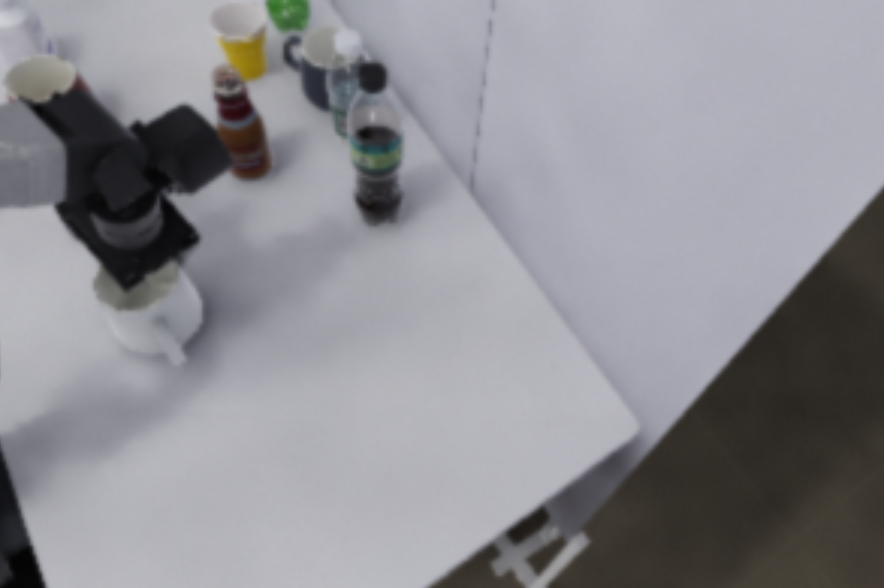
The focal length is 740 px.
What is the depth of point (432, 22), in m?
0.872
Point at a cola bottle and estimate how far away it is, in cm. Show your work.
Location: (369, 146)
Edges: (346, 143), (404, 143)
Size in pixels = 404 - 346 = 58 px
Physical size ≈ 6.3 cm
Depth = focal length * physical size / size in pixels = 740 * 6.3 / 58 = 80.4 cm
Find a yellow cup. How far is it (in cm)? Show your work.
Location: (248, 22)
Edges: (208, 21), (265, 21)
Size in pixels = 265 - 208 = 57 px
Physical size ≈ 7.4 cm
Depth = focal length * physical size / size in pixels = 740 * 7.4 / 57 = 96.1 cm
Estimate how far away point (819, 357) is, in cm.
180.6
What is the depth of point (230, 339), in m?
0.847
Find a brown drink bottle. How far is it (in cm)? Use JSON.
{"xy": [227, 82], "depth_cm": 83.2}
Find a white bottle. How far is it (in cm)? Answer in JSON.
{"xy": [19, 28], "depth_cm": 93.5}
